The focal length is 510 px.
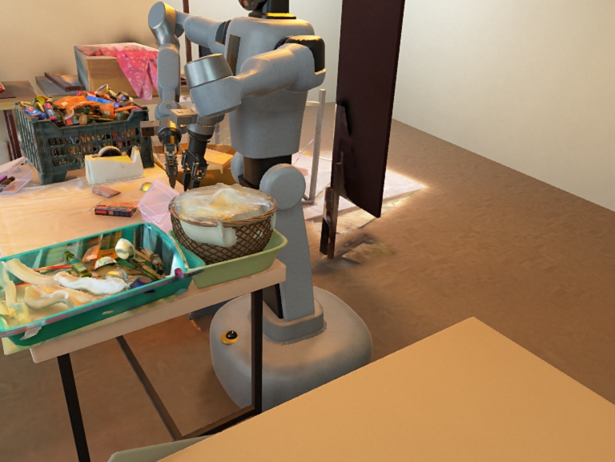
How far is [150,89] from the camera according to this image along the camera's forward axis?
262.5cm

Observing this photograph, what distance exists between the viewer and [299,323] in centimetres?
177.1

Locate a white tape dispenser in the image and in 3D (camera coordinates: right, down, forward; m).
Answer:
(96, 175), at (-0.757, -0.200, 1.840)

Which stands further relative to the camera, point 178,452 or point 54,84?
point 54,84

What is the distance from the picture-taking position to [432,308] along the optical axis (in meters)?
2.481

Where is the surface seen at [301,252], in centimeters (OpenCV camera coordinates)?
(-2.0, 6.9, 167.0)

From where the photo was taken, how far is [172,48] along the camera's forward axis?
5.636ft

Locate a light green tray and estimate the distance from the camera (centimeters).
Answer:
(237, 272), 127.3 centimeters

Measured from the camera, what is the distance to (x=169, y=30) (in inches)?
68.05

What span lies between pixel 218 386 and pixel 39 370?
68.7 centimetres

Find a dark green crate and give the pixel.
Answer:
(30, 130)

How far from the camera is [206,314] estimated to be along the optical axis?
2.316 metres

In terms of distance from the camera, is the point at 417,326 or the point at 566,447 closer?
the point at 566,447

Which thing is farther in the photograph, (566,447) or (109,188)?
(109,188)

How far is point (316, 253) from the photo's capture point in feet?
9.449

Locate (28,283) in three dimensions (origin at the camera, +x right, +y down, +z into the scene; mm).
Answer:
(-655, 123, 1205)

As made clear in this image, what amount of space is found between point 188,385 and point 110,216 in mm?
730

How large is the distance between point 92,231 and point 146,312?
1.551 ft

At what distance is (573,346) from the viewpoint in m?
2.264

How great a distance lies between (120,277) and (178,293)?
0.460 feet
